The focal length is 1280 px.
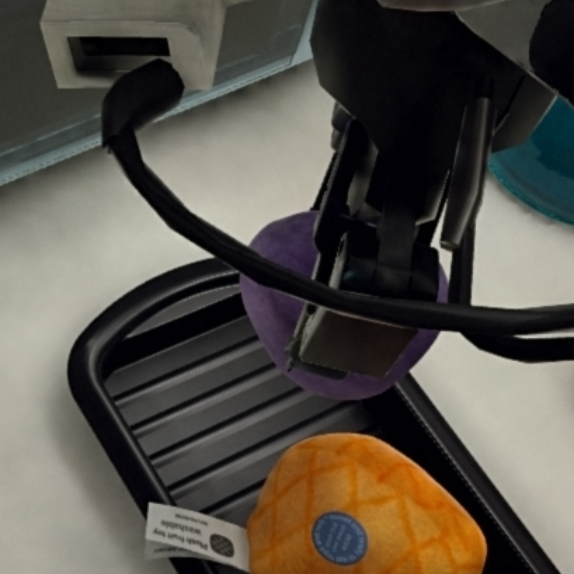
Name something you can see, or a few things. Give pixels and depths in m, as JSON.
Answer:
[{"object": "orange pineapple", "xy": [379, 524], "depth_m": 0.508}]

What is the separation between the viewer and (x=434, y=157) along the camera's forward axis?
34.6 cm

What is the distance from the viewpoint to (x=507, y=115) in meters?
0.339

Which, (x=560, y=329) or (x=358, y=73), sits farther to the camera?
(x=358, y=73)

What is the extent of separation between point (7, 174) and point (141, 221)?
0.270ft

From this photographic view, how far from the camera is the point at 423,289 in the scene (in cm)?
34.7

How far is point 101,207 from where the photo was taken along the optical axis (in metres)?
0.676

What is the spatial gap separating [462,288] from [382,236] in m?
0.075

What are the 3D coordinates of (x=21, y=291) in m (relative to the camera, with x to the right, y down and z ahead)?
(-0.132, 0.002, 0.635)

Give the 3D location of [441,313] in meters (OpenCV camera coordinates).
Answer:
(0.029, 0.005, 0.242)

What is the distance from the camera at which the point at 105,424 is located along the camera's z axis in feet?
1.868

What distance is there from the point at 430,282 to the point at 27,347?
317mm

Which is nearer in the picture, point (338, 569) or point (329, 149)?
point (338, 569)

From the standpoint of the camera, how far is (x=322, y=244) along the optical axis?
39.3 centimetres

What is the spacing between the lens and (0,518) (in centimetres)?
56.5

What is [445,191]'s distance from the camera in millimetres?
381

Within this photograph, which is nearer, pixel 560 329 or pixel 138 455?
pixel 560 329

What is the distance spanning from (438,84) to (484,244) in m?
0.407
